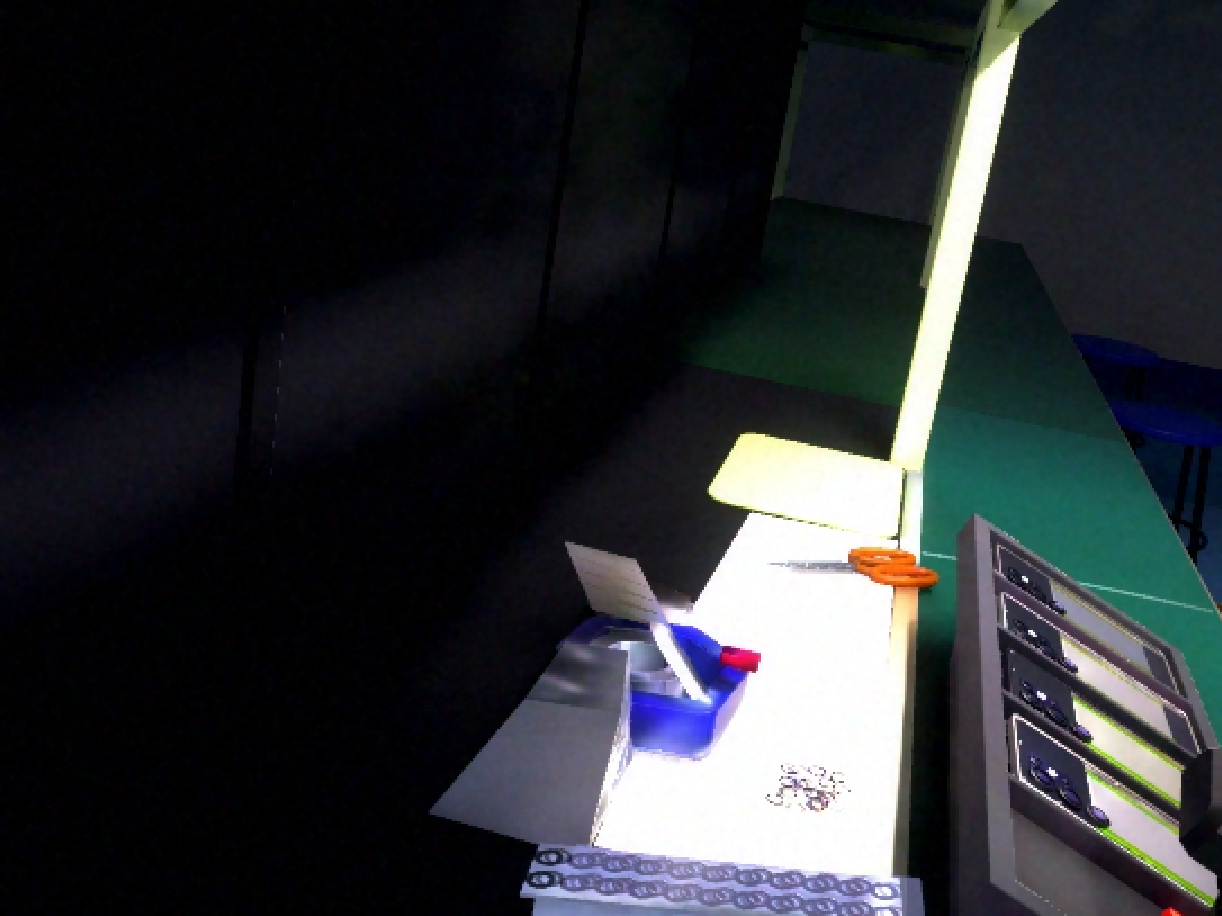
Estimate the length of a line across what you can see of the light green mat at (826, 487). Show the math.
True span ≈ 19.9 cm
Edges: (722, 464), (899, 503)
Span in the image = √((899 − 722)² + (503 − 464)²) = 181 px
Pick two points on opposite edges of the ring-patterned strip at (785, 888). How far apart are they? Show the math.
True span ≈ 17.0 cm
Edges: (569, 866), (922, 903)
Span in the image = √((922 − 569)² + (903 − 866)²) = 355 px
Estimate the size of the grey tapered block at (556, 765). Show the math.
True span ≈ 11.4 cm
Edges: (505, 834), (630, 668)
Span in the image = √((630 − 505)² + (834 − 668)²) = 208 px
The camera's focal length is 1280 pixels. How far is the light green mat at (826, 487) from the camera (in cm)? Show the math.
Distance = focal length × true span ÷ span in the image = 1280 × 19.9 ÷ 181 = 140.7 cm
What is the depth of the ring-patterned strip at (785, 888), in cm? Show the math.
Distance = focal length × true span ÷ span in the image = 1280 × 17.0 ÷ 355 = 61.3 cm
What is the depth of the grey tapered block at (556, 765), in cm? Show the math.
Distance = focal length × true span ÷ span in the image = 1280 × 11.4 ÷ 208 = 70.2 cm
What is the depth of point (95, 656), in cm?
64.4
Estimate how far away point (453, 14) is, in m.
0.920
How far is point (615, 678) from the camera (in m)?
0.737
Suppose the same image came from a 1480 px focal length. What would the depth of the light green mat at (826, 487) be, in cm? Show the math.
Distance = focal length × true span ÷ span in the image = 1480 × 19.9 ÷ 181 = 162.7 cm
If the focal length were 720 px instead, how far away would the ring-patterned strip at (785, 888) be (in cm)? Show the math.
Distance = focal length × true span ÷ span in the image = 720 × 17.0 ÷ 355 = 34.5 cm
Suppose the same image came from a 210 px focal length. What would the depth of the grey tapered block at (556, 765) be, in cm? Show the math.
Distance = focal length × true span ÷ span in the image = 210 × 11.4 ÷ 208 = 11.5 cm
